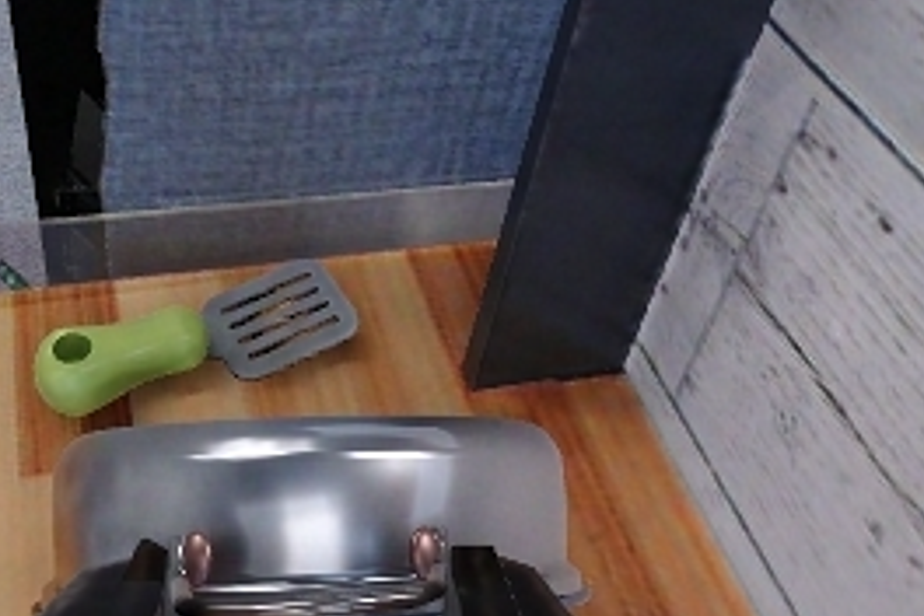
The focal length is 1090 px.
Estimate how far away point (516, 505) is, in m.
0.172
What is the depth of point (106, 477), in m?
0.172
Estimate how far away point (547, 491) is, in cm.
18.1
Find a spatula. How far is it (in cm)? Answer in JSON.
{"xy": [71, 383], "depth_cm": 28.2}
